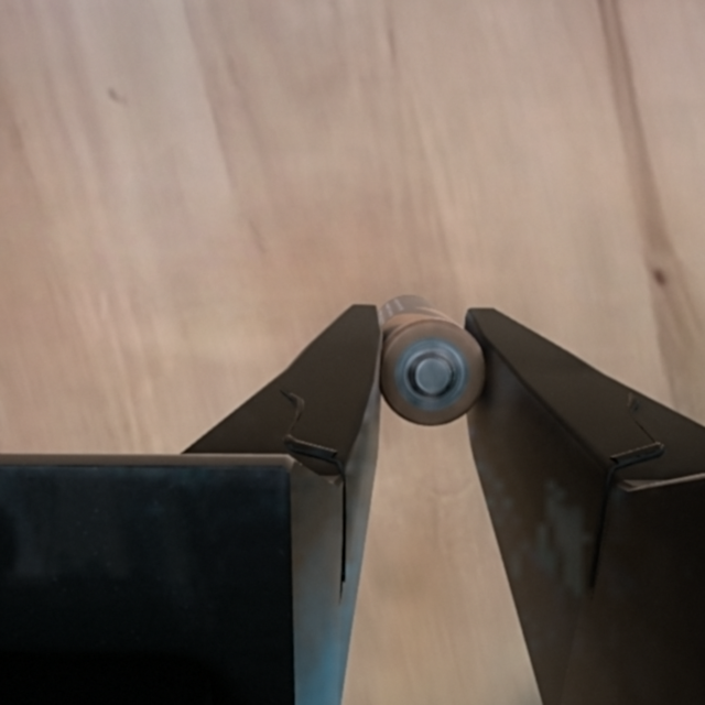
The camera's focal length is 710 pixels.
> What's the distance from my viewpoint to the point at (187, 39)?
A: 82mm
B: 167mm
B
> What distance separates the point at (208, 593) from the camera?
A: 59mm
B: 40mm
B
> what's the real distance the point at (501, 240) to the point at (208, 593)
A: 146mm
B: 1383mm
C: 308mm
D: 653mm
A
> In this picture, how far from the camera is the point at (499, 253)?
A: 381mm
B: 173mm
B
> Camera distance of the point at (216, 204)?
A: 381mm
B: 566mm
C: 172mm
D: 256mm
C
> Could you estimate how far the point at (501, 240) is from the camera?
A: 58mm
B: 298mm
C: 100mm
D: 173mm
D
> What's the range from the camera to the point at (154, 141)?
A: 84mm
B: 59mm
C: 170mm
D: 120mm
C
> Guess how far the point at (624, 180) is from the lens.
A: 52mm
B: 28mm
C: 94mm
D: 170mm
D
